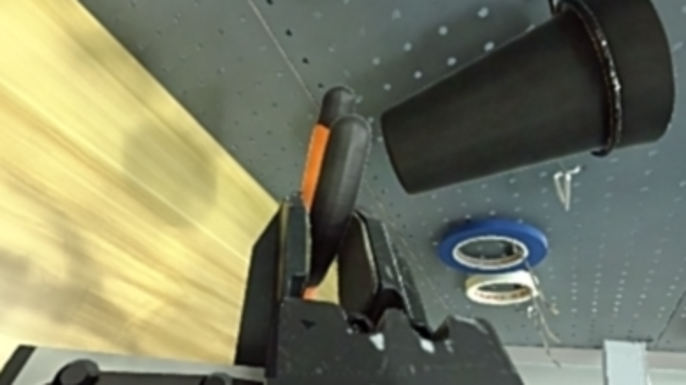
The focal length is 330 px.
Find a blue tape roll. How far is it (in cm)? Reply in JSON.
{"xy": [528, 243], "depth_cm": 38.3}
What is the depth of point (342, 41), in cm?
25.3
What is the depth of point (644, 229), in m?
0.35
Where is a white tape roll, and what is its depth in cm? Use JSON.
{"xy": [509, 296], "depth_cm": 51.0}
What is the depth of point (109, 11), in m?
0.27
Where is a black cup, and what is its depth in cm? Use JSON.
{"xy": [540, 74], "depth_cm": 15.8}
